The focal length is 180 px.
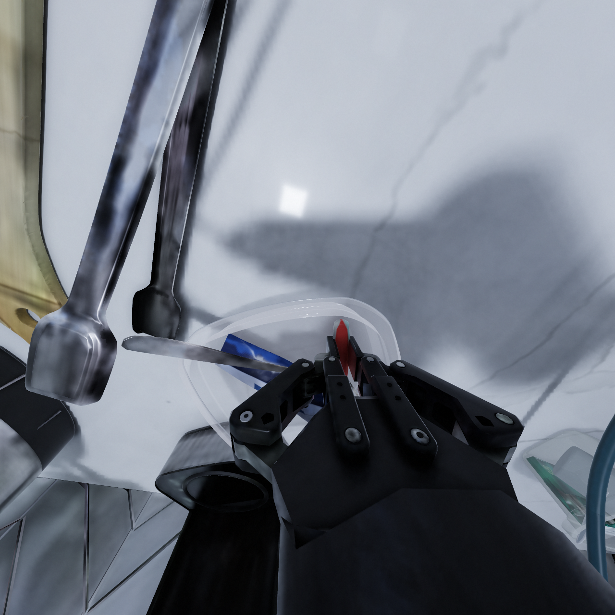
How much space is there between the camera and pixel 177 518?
0.969ft

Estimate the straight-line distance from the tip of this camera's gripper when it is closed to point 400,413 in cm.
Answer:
9.4

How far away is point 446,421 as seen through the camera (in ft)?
0.329

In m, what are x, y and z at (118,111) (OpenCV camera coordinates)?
(-0.111, -0.115, 0.106)

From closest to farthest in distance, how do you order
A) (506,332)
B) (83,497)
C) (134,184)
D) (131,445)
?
(134,184) → (506,332) → (131,445) → (83,497)

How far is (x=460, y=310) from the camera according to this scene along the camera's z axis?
0.158 metres

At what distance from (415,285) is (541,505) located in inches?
20.23

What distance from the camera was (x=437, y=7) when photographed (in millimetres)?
89

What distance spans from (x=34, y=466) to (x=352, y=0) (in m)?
0.462

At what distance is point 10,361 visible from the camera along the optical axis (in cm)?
18.2

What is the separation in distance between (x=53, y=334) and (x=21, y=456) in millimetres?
231

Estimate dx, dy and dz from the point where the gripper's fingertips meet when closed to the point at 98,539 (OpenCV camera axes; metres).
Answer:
(-0.330, 0.298, 0.090)

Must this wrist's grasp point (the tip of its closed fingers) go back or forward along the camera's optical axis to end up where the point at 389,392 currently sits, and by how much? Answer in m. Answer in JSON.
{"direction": "back", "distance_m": 0.081}

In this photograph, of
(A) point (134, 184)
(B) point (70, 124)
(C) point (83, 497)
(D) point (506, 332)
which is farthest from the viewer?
(C) point (83, 497)

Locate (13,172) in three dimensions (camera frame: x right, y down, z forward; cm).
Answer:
(-18.2, -8.3, 11.2)

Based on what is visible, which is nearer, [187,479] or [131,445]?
[187,479]

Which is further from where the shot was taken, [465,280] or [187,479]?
[187,479]

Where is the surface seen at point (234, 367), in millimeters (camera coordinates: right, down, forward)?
(-68, 56, 170)

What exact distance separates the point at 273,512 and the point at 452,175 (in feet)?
1.266

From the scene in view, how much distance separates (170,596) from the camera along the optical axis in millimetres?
185

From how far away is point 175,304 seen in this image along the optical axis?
0.155 m

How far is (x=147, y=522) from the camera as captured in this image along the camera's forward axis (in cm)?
28.4

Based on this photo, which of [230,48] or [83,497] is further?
[83,497]

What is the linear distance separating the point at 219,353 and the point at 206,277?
64 mm

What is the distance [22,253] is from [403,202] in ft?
0.910

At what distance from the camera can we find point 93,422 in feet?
0.758

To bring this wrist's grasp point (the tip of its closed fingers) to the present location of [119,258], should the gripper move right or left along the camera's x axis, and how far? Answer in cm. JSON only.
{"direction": "left", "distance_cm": 12.4}
